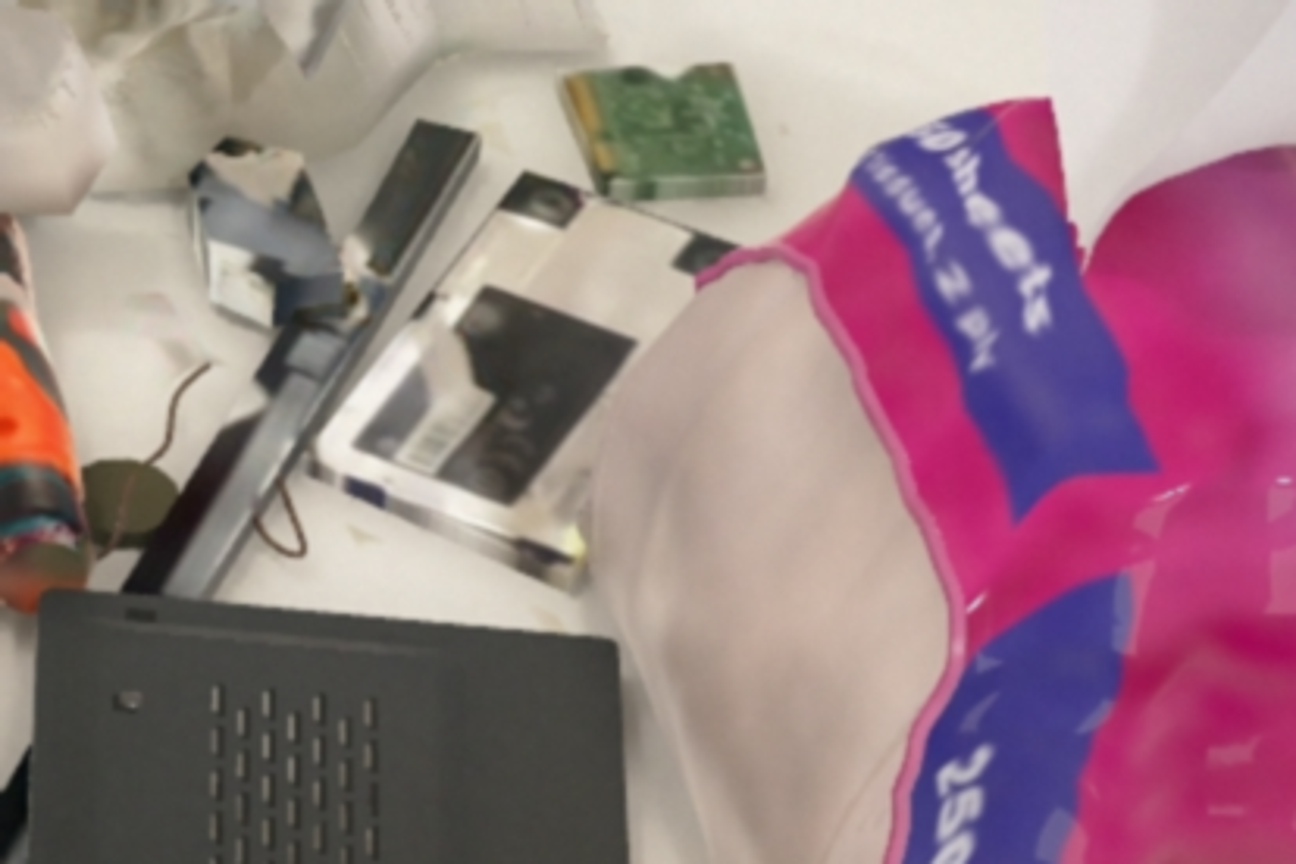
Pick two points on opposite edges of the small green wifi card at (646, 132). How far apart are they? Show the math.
Physical span ≈ 2.7 cm
Edges: (573, 136), (754, 127)
Apparent span = √((754 - 573)² + (136 - 127)²) = 181 px
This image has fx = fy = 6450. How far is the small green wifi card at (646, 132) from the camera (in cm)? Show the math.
Distance = focal length · physical span / apparent span = 6450 · 2.7 / 181 = 96.2 cm
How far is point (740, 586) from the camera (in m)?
0.82
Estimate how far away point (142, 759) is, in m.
0.82
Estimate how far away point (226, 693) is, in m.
0.83
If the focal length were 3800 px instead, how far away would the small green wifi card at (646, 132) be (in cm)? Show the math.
Distance = focal length · physical span / apparent span = 3800 · 2.7 / 181 = 56.7 cm
